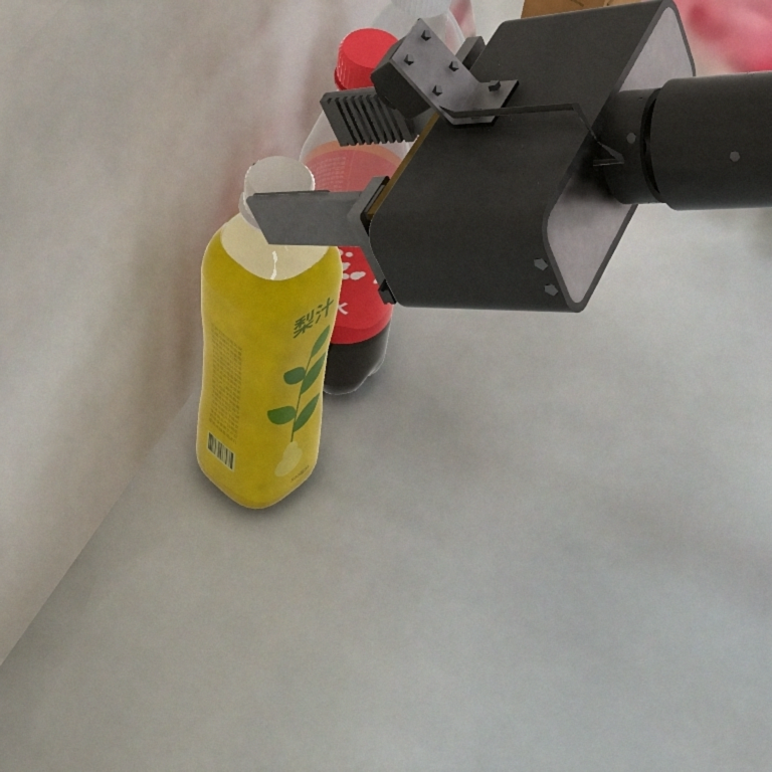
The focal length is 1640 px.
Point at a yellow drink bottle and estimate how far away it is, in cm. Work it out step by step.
Pixel: (237, 430)
Edge pixels: (204, 343), (326, 360)
Size in the image = sqrt((326 - 204)^2 + (360 - 343)^2) = 123 px
Physical size ≈ 5.9 cm
Depth = focal length * physical size / size in the image = 1640 * 5.9 / 123 = 78.7 cm
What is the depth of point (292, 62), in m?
0.827
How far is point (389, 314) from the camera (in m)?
0.869
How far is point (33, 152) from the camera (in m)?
0.593
